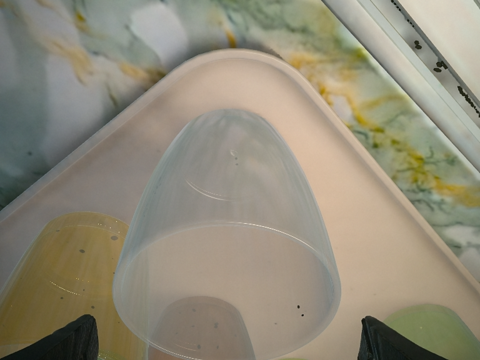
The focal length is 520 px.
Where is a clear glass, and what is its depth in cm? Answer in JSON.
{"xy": [235, 292], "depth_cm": 21.1}
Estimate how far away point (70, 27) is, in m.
0.195
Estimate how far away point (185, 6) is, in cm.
19.0
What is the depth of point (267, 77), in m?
0.206
